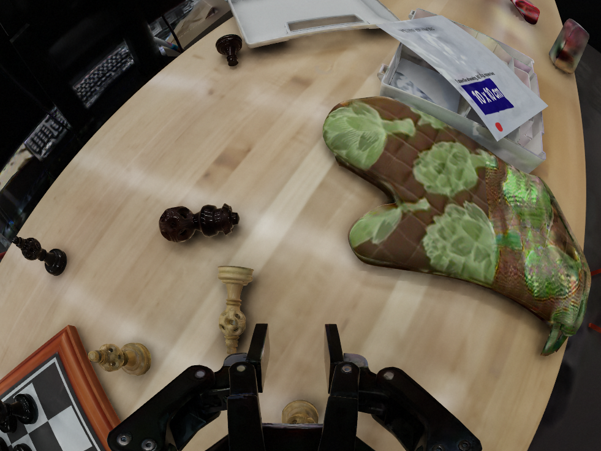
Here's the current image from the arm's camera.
- From the camera's point of view, which is nearer: the point at (313, 150) or the point at (421, 180)?
= point at (421, 180)
- How far back from the lens is the point at (573, 33), in cm? Number only.
= 32
- is the camera less than 80 cm away from the point at (315, 37)
(yes/no)
= yes
- Is the point at (315, 220) set back farther from the camera than the point at (357, 16)? (yes/no)
= no
- Camera distance of the point at (441, 70), in cm? Number only.
= 27
